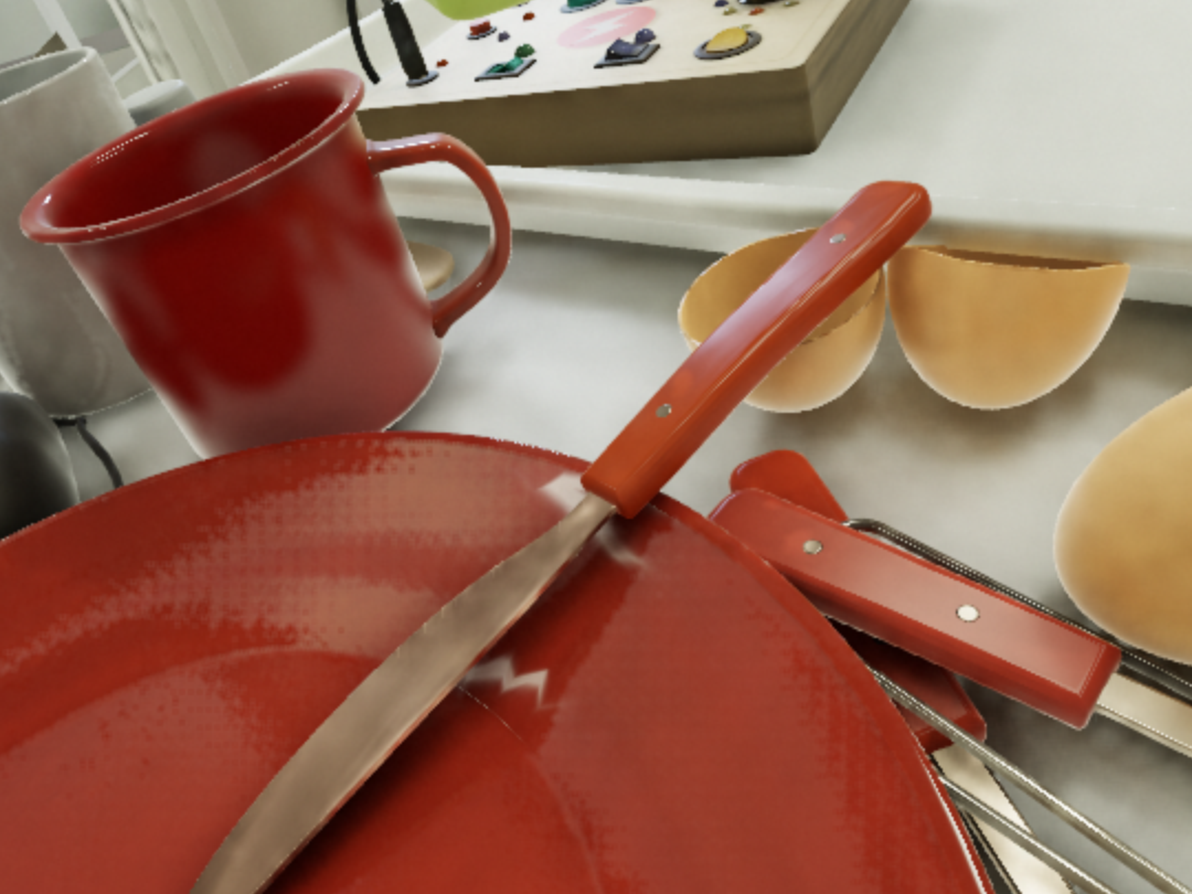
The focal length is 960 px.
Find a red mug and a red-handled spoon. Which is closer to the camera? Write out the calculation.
Red mug: pixel (162, 226), depth: about 21.2 cm
Red-handled spoon: pixel (1054, 674), depth: about 13.5 cm
Depths: 13.5 < 21.2
Closer: red-handled spoon
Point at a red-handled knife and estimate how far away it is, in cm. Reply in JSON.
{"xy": [711, 380], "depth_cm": 17.8}
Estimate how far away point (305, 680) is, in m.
0.19
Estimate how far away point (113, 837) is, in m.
0.18
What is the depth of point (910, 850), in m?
0.12
